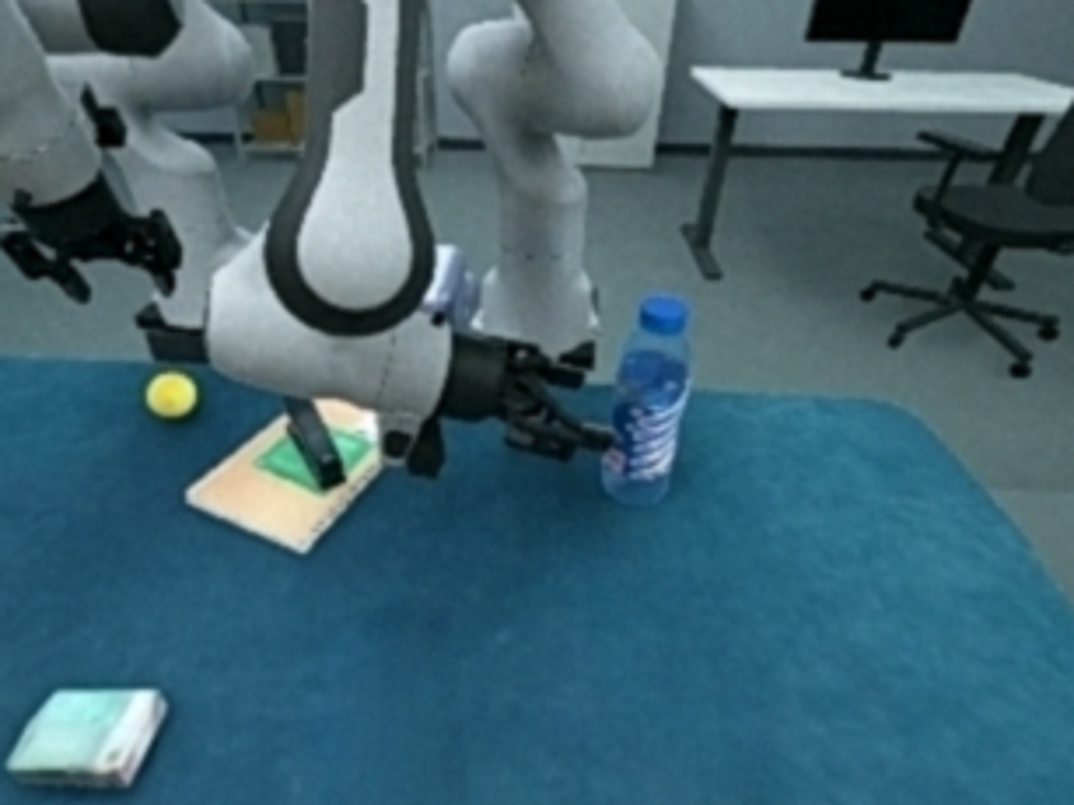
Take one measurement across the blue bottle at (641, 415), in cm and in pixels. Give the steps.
Actual size ≈ 6.0 cm
Opposite edges: (612, 411), (678, 421)
Apparent size = √((678 − 612)² + (421 − 411)²) = 67 px
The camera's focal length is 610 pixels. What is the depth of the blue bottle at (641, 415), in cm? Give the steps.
Distance = focal length × actual size / apparent size = 610 × 6.0 / 67 = 54.6 cm
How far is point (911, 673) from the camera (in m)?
0.480
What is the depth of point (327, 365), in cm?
44.5
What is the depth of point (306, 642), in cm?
49.8
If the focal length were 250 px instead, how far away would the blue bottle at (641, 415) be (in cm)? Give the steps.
Distance = focal length × actual size / apparent size = 250 × 6.0 / 67 = 22.4 cm
